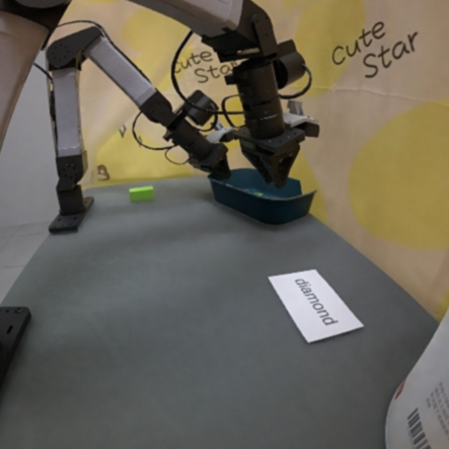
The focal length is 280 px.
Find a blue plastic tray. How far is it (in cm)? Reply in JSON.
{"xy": [267, 209], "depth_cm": 51.1}
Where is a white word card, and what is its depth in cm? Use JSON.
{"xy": [328, 311], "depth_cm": 30.0}
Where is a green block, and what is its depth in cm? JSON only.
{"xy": [141, 196], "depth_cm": 70.0}
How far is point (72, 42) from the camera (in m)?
0.44
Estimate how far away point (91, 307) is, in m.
0.34
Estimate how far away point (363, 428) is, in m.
0.16
